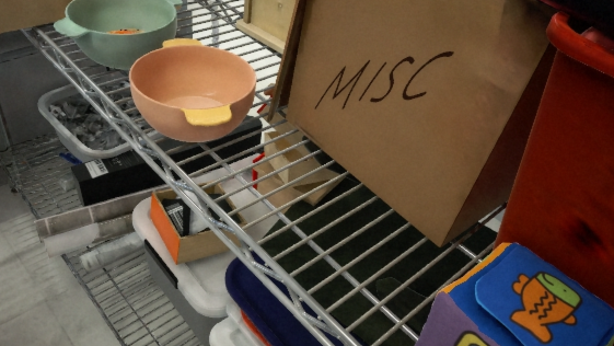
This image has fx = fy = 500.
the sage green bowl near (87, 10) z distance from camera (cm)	58.5
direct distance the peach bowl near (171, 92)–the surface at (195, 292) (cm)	42.4
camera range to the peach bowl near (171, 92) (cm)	52.7
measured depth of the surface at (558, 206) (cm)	30.5
